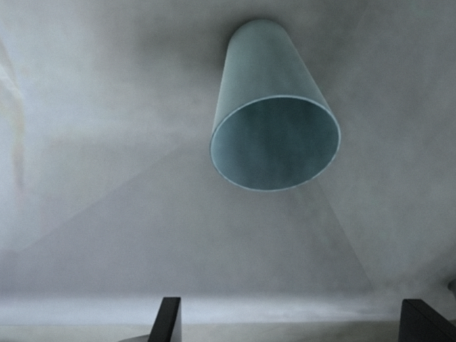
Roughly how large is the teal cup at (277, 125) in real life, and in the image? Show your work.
Actual span ≈ 11.4 cm
Endpoints: (265, 191), (293, 44)
Span in the image = √((293 - 265)² + (191 - 44)²) = 150 px
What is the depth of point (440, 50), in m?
0.257
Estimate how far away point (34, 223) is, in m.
0.329
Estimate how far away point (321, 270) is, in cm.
35.8
